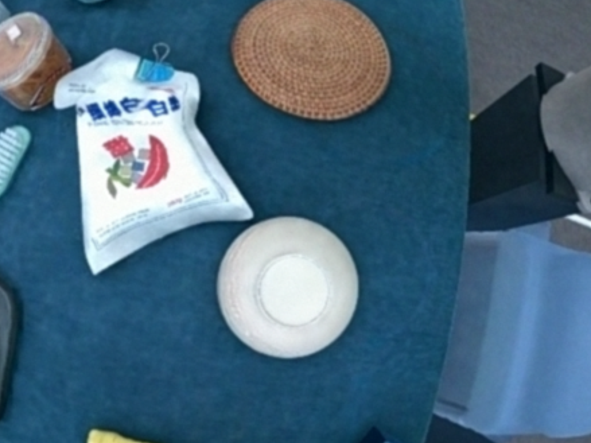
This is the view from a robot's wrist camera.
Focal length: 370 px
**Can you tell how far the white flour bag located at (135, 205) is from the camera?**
26.0 centimeters

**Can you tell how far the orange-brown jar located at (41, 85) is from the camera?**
27.0 centimeters

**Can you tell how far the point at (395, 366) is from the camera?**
30.2 centimeters

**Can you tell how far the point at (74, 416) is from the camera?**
26.1 centimeters

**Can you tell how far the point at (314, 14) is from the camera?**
33.8 centimeters

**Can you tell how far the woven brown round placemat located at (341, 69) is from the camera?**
33.0 centimeters

